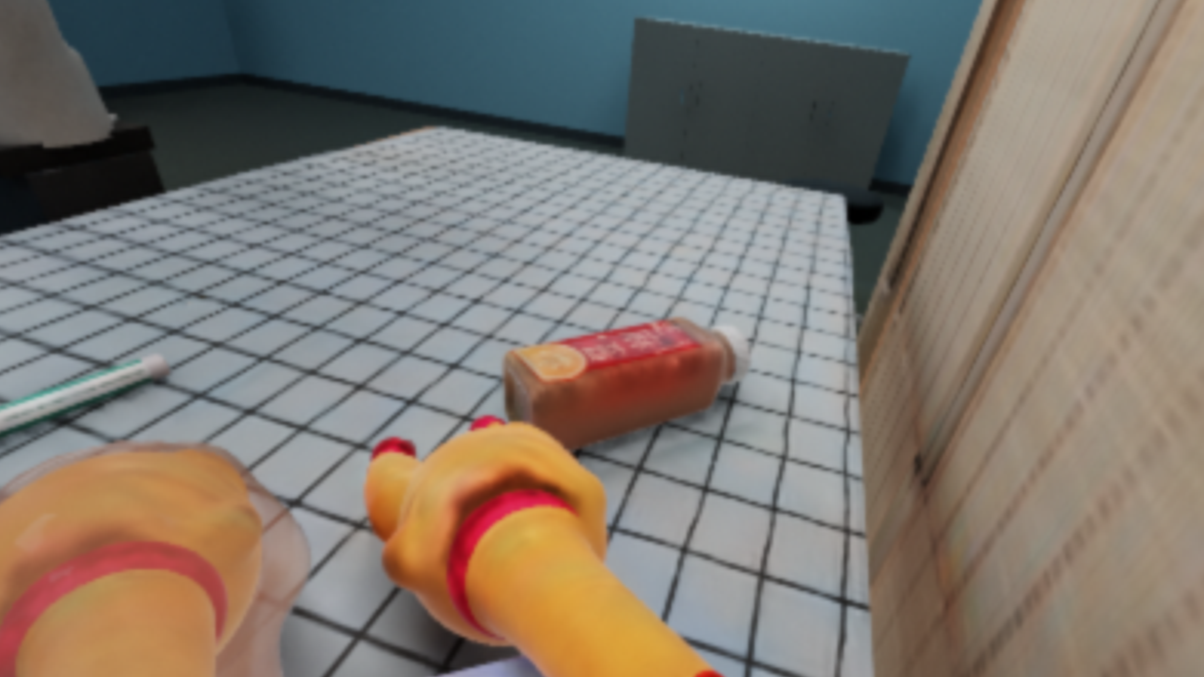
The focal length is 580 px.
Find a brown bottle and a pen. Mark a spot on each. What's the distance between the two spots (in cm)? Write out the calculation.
Brown bottle: pixel (580, 392), depth ≈ 31.7 cm
Pen: pixel (10, 416), depth ≈ 30.2 cm
Offset across the image ≈ 29.6 cm
Depth offset = 31.7 − 30.2 = 1.5 cm
Distance = √(offset across the image² + depth offset²) = √(29.6² + 1.5²) = 29.6 cm
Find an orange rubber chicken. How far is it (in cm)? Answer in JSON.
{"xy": [441, 518], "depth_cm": 17.1}
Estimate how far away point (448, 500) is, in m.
0.175
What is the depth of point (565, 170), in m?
0.867
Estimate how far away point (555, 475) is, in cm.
18.2
